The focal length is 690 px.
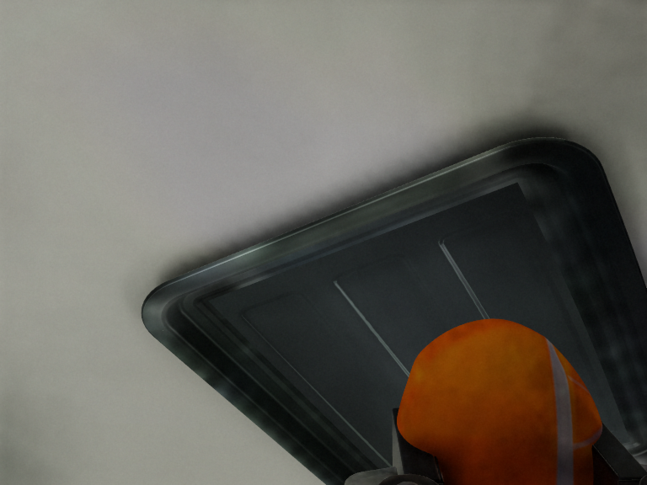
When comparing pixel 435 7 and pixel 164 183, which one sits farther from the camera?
pixel 164 183

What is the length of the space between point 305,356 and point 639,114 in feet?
0.510

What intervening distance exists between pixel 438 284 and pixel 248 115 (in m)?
0.096

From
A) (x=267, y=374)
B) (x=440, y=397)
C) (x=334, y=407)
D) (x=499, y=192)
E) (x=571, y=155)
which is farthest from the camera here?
(x=334, y=407)

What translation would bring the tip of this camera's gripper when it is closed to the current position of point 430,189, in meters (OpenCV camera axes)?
(-0.007, -0.065, 0.043)

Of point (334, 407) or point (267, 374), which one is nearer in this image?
point (267, 374)

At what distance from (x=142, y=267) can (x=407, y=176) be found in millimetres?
101

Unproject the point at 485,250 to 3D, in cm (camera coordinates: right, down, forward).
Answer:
(5.7, 0.3, 24.0)

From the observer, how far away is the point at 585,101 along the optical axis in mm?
198

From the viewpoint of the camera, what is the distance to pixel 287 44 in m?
0.185

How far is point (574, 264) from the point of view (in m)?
0.242

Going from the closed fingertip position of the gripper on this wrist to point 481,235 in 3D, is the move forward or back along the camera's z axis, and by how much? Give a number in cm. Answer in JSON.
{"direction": "forward", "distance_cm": 7.0}

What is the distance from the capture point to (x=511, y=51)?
0.614 feet

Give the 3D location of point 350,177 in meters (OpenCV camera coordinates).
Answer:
(0.009, -0.021, 0.219)

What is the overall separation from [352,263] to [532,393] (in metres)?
0.114

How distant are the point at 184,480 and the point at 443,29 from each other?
0.283m

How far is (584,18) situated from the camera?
180mm

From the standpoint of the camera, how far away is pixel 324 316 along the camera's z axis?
26.4 centimetres

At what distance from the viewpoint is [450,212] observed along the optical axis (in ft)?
0.741

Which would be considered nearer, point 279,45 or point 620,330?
point 279,45

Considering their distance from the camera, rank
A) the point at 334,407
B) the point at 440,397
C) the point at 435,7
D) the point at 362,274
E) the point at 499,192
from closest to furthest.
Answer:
the point at 440,397
the point at 435,7
the point at 499,192
the point at 362,274
the point at 334,407

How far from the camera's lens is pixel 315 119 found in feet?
0.666

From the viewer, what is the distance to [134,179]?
0.219m

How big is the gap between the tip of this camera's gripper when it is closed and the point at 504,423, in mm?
36

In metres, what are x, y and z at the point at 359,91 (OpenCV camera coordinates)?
(0.010, -0.043, 0.196)

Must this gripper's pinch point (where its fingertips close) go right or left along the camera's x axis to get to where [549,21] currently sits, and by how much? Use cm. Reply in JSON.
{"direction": "right", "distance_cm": 2.0}
